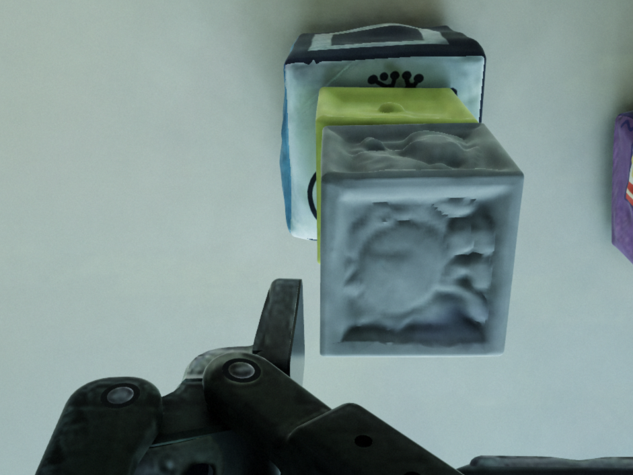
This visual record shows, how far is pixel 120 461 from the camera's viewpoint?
98 millimetres

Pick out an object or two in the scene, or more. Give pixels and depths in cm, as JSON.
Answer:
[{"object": "grey block", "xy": [454, 263], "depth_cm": 19.8}]

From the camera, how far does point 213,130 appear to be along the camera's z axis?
14.84 inches

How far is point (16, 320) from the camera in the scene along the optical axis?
16.71 inches

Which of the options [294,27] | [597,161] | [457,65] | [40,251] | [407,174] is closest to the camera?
[407,174]

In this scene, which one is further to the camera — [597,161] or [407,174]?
[597,161]

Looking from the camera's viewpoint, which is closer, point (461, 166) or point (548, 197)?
point (461, 166)

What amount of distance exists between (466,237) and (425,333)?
0.104ft

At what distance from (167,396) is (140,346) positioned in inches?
12.70

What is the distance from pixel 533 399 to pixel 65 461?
0.387m

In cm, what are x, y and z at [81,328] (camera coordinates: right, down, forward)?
(-14.0, 5.4, 42.6)

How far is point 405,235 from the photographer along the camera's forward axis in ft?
0.633

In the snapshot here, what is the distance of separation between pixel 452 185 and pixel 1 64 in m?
0.278

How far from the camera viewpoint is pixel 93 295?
417mm

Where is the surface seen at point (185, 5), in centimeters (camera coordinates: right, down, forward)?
(-6.5, -11.5, 35.3)

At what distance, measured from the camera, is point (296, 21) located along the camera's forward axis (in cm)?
35.5

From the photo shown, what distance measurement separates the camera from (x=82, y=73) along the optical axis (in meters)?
0.367

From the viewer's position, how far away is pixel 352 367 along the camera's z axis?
1.417 feet
